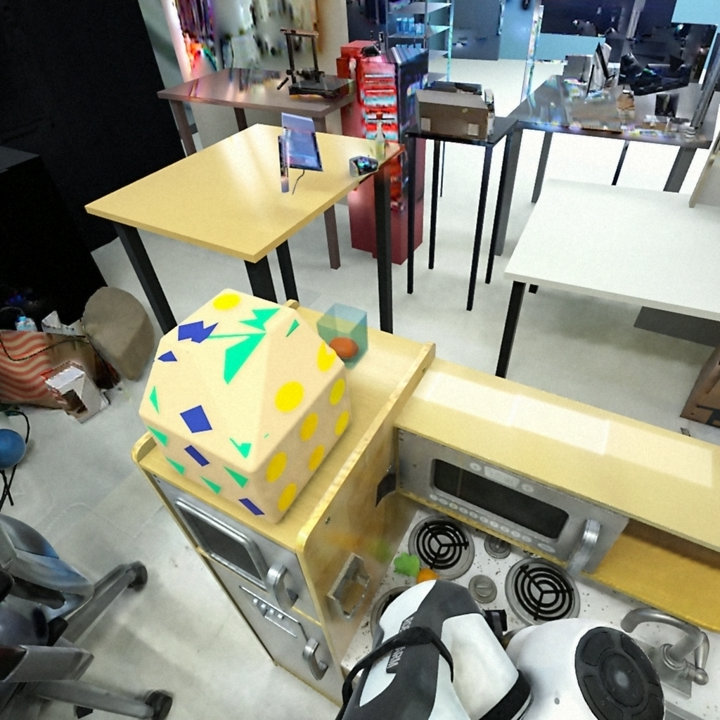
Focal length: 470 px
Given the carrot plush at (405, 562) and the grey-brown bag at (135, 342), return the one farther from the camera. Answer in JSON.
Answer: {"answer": "grey-brown bag"}
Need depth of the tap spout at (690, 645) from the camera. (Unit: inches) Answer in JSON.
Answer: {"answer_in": 27.1}
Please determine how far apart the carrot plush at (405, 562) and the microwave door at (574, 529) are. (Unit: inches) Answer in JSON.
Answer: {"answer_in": 16.2}
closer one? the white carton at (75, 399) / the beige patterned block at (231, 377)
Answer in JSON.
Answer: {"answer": "beige patterned block"}
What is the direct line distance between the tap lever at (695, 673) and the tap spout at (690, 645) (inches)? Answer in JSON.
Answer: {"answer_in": 3.9}
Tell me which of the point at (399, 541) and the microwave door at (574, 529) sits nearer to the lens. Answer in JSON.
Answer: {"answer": "microwave door at (574, 529)"}
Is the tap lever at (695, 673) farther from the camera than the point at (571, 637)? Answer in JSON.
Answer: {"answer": true}
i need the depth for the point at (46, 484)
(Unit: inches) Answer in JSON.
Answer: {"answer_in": 71.4}
